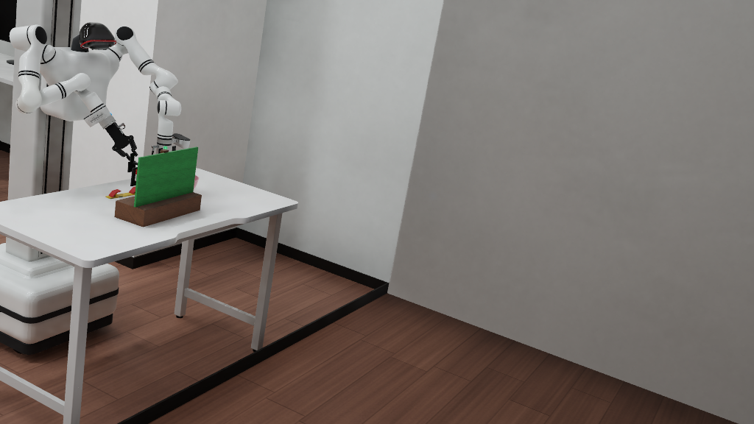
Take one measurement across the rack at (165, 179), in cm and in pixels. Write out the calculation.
True size: about 25.3 cm
Edges: (153, 154), (159, 222)
Size in pixels = sqrt((159 - 153)^2 + (222 - 154)^2) = 68 px
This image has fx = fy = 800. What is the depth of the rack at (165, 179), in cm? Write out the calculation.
Distance from the camera = focal length * true size / size in pixels = 800 * 25.3 / 68 = 297.6 cm
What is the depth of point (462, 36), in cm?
421.3
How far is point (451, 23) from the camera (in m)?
4.231
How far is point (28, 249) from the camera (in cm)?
335.7
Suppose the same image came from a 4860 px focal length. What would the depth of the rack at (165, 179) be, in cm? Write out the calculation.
Distance from the camera = focal length * true size / size in pixels = 4860 * 25.3 / 68 = 1808.2 cm
